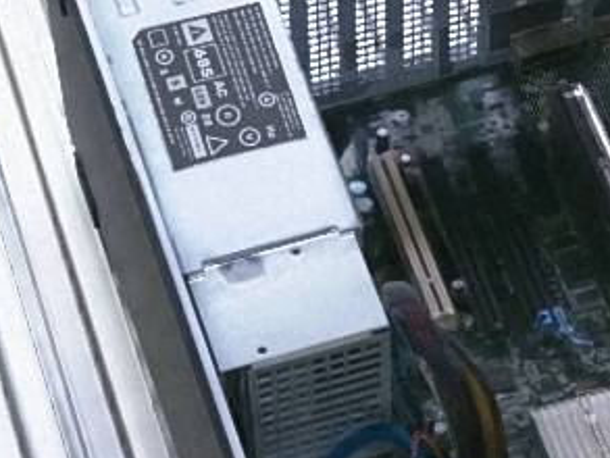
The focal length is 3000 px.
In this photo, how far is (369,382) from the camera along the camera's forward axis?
1.07m

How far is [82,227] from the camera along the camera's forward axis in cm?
128.3

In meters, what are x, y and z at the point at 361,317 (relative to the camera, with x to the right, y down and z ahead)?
(0.020, 0.031, 1.045)

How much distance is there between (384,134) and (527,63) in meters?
0.07

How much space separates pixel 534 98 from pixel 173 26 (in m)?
0.22

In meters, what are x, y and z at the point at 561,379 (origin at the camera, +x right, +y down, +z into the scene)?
(0.102, 0.060, 1.198)

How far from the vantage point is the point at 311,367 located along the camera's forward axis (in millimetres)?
1049

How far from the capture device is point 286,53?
1111 millimetres

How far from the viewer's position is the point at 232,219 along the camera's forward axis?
1069mm

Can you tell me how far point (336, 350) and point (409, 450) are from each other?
0.06 meters

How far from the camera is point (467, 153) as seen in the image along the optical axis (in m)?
1.25

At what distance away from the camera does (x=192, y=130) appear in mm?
1092

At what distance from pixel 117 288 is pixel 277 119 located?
0.21 meters

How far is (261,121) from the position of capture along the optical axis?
3.587 ft

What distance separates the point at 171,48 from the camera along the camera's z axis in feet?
3.65

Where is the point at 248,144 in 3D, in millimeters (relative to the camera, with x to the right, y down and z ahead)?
(-20, -30, 1087)
